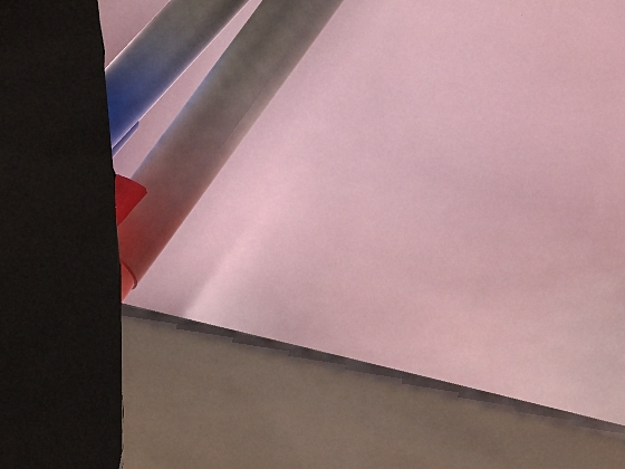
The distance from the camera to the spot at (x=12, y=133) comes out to 37.6 cm.
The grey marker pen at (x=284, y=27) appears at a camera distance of 67.0 cm.
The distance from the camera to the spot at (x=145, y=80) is 66.1 cm.
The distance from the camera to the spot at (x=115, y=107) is 65.6 cm.
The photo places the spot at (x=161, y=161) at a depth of 65.1 cm.
